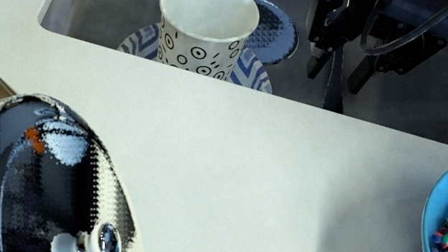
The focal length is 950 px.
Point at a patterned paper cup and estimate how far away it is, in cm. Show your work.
Pixel: (204, 45)
Endpoints: (161, 12), (248, 37)
Size in the image = √((248 − 161)² + (37 − 12)²) = 91 px
True size ≈ 7.6 cm
Depth = focal length × true size / size in the image = 950 × 7.6 / 91 = 79.3 cm
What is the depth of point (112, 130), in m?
0.63
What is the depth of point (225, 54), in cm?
81.6
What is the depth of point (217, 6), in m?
0.87
